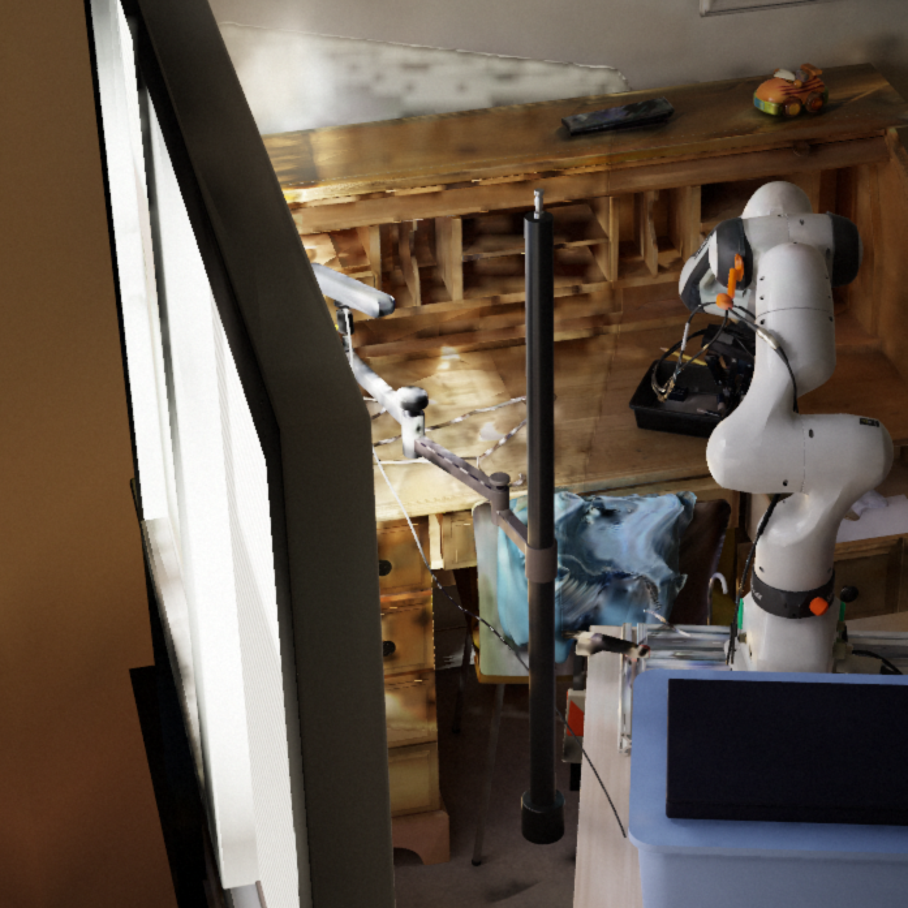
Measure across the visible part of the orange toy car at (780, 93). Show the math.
Real span ≈ 12.2 cm
Opposite edges: (753, 98), (824, 85)
Span in pixels = √((824 − 753)² + (98 − 85)²) = 72 px
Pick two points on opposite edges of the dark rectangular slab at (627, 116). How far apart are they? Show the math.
Real span ≈ 18.8 cm
Opposite edges: (566, 129), (674, 108)
Span in pixels = √((674 − 566)² + (129 − 108)²) = 110 px
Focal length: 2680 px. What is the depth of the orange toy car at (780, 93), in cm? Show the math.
Distance from the camera = focal length × real span / span in pixels = 2680 × 12.2 / 72 = 454.1 cm
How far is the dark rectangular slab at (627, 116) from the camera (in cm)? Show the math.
Distance from the camera = focal length × real span / span in pixels = 2680 × 18.8 / 110 = 458.0 cm
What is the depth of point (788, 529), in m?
3.747
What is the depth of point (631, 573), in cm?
420.4
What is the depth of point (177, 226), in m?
2.906
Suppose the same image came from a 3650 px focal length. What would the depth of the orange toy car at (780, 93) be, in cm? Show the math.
Distance from the camera = focal length × real span / span in pixels = 3650 × 12.2 / 72 = 618.5 cm
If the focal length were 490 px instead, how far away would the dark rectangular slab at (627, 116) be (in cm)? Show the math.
Distance from the camera = focal length × real span / span in pixels = 490 × 18.8 / 110 = 83.7 cm
